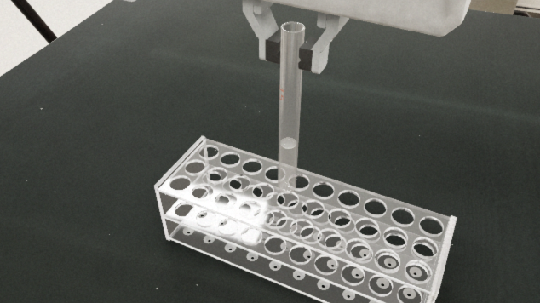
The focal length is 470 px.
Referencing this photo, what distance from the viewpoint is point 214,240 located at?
456 millimetres

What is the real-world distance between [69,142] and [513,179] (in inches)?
20.98

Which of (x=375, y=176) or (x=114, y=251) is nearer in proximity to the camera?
(x=114, y=251)

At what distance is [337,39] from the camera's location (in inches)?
31.14

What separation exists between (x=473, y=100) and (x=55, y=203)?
553 millimetres

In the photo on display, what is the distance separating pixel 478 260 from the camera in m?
0.445

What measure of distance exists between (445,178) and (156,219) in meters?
0.325

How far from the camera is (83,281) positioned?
16.86 inches

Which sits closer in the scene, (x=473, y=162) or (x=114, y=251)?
(x=114, y=251)

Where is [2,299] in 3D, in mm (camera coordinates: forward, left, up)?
(414, 237, -131)

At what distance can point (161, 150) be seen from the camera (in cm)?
57.0

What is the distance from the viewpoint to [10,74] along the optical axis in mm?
705

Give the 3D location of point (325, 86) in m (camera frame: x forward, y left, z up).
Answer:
(0.680, -0.082, 0.095)

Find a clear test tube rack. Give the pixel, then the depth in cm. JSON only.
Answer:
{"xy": [278, 230], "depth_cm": 38.0}

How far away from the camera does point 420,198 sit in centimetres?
50.7

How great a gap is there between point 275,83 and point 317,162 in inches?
7.07

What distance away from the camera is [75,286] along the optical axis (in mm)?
424

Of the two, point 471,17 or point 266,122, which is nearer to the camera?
point 266,122
